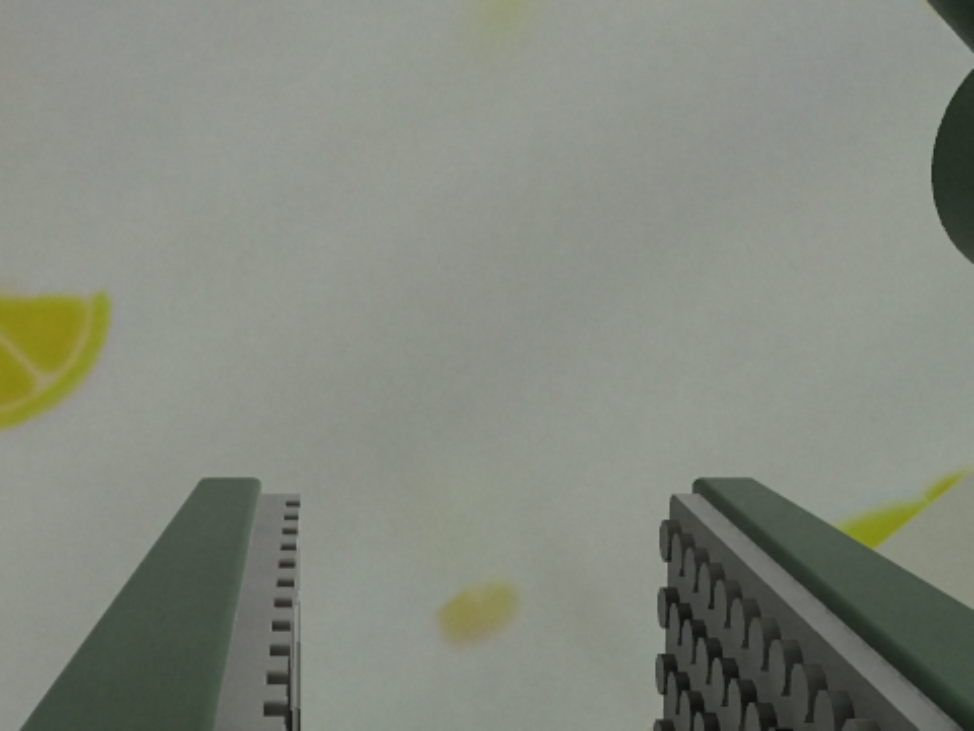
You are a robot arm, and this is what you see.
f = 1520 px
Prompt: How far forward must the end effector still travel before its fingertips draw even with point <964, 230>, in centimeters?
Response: 26.2 centimeters

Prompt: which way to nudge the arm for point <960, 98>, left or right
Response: right

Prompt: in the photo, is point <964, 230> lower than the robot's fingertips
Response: no

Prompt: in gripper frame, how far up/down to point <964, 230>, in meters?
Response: up by 0.019 meters

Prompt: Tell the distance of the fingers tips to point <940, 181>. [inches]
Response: 12.0 inches

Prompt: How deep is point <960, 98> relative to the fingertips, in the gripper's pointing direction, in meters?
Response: 0.265 meters

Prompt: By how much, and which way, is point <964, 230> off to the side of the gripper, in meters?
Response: right by 0.145 meters

